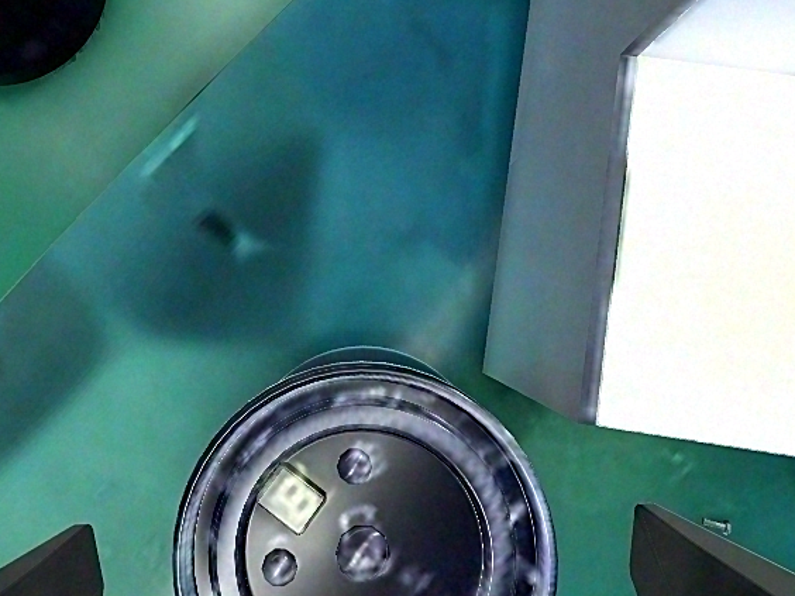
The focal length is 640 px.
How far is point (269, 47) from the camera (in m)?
0.205
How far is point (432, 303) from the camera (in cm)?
19.5
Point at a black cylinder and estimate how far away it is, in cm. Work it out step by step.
Pixel: (362, 574)
Edges: (176, 522), (552, 522)
Size in pixels = 552 - 176 = 376 px
Physical size ≈ 7.0 cm
Depth = focal length × physical size / size in pixels = 640 × 7.0 / 376 = 11.9 cm
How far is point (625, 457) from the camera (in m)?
0.189
